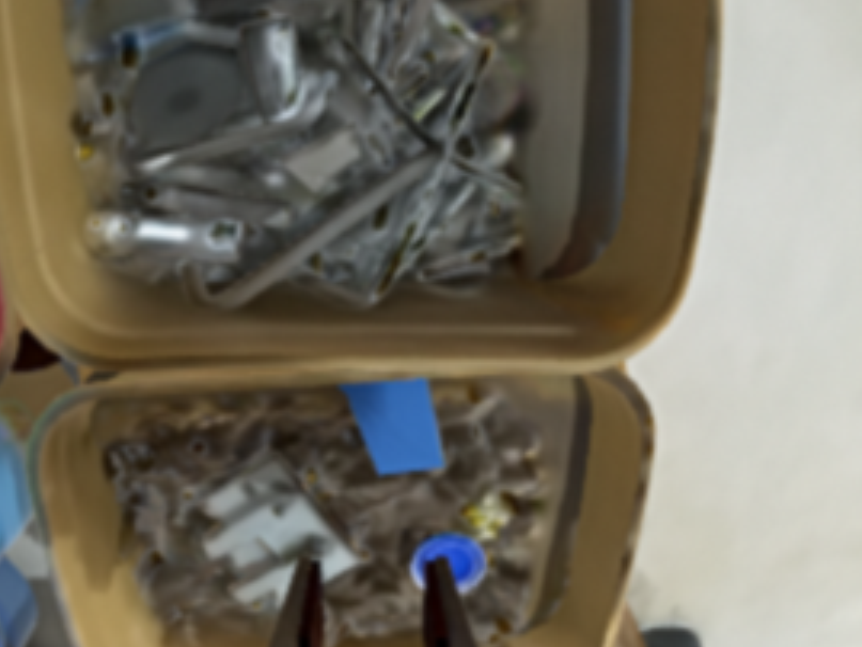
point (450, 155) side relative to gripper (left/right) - Right
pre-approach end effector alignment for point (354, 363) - 0.5 centimeters to the left / 6.4 centimeters up
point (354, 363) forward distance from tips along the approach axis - 1.8 centimeters
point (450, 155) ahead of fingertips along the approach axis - 3.8 centimeters
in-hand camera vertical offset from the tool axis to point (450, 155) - 12.4 centimeters up
